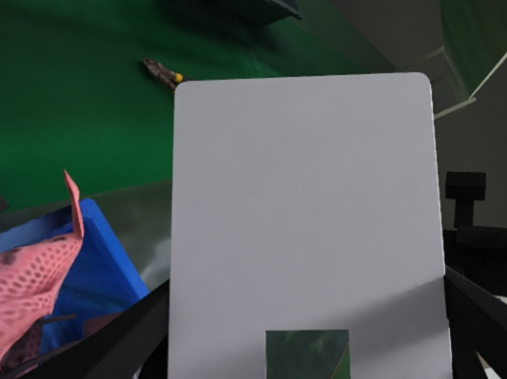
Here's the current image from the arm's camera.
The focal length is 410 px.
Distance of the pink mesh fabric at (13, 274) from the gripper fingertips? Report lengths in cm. 14.3
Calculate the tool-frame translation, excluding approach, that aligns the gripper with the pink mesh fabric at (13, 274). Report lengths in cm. left by 12.7 / down by 4.2
